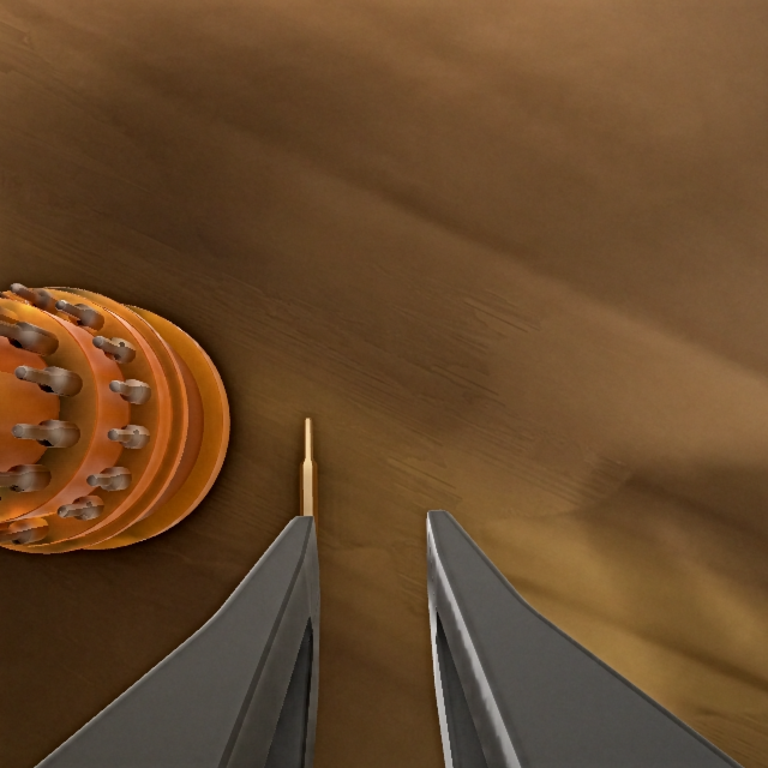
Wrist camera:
Compared with the jaws, pixel (x=73, y=249) is off to the left.
Compared with the jaws, pixel (x=713, y=321) is off to the right.
Using the gripper's own axes, the move from the fingertips to pixel (x=391, y=91) is 0.007 meters right, 0.050 meters up and 0.109 meters forward.
In the pointing direction, the distance still to close between the jaws and pixel (x=713, y=321) is 0.074 meters.
